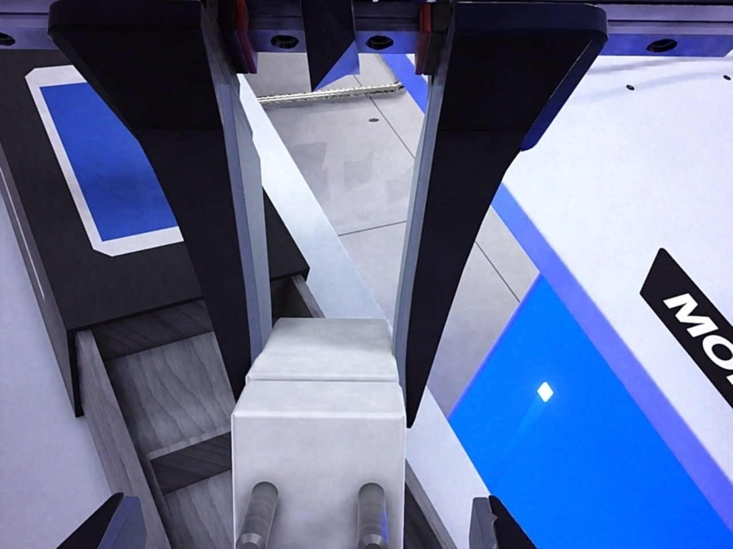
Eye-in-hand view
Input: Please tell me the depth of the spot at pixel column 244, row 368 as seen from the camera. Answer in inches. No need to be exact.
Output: Approximately 5 in.
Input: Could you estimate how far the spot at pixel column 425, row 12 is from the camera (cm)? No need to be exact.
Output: Approximately 14 cm.
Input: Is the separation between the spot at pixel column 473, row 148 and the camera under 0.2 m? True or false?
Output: true
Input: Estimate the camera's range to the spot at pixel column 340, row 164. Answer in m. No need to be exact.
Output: 1.47 m, roughly.
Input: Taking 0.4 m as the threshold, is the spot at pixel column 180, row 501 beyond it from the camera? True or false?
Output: false
